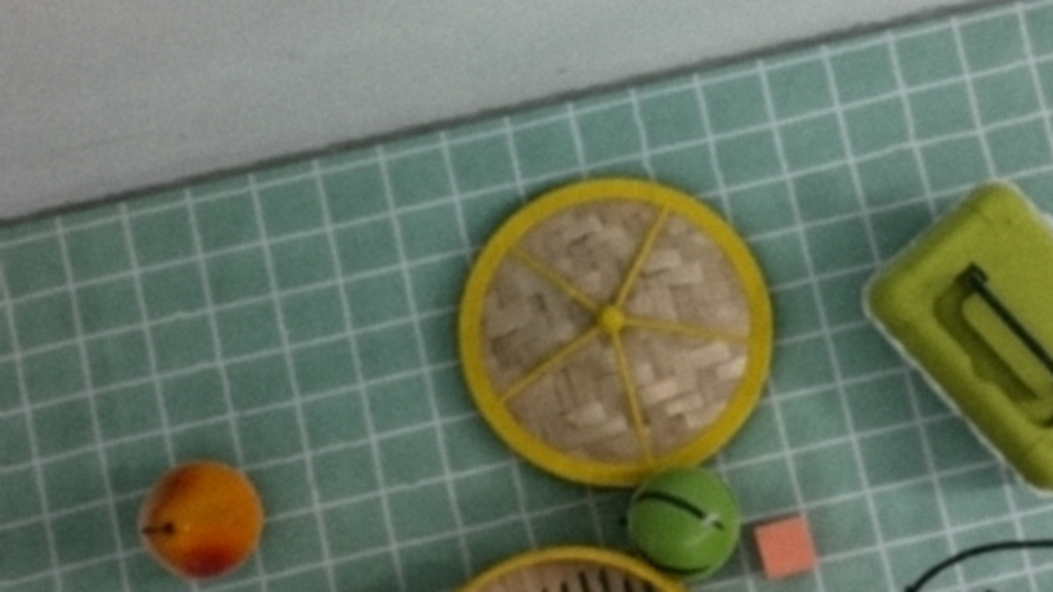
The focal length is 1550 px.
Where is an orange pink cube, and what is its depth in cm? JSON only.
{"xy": [791, 542], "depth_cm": 104.0}
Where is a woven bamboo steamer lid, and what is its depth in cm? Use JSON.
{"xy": [660, 356], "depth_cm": 106.5}
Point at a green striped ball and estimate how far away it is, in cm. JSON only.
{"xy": [688, 540], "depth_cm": 100.5}
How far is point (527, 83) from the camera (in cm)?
110.7
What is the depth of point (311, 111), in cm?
105.9
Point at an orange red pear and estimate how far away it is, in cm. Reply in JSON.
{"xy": [197, 508], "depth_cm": 101.5}
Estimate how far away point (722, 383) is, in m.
1.070
